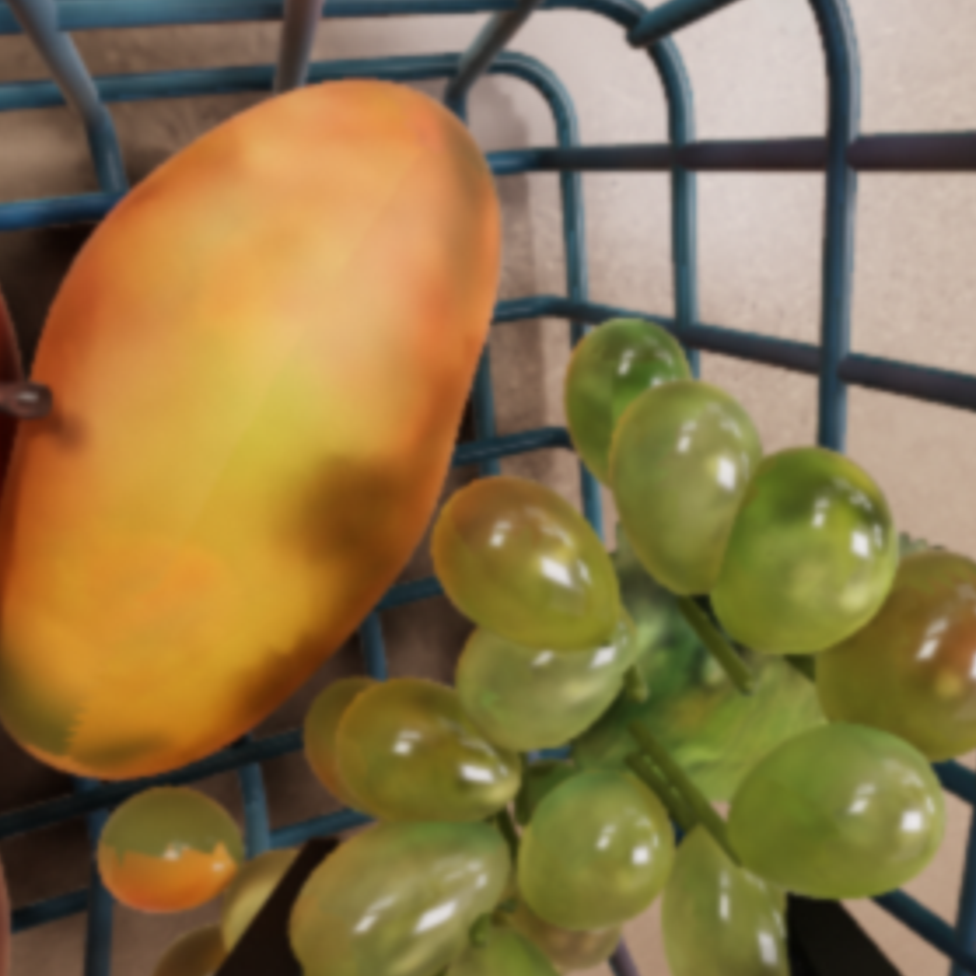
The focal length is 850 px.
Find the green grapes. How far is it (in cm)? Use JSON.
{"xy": [851, 687], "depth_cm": 9.0}
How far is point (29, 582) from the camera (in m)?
0.104
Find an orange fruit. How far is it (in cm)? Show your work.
Pixel: (197, 585)
Edge pixels: (136, 776), (337, 80)
Apparent span = √((337 - 136)² + (776 - 80)²) = 724 px
Actual span ≈ 9.7 cm
Depth = focal length · actual span / apparent span = 850 · 9.7 / 724 = 11.4 cm
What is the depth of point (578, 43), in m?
0.162
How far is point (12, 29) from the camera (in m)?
0.097
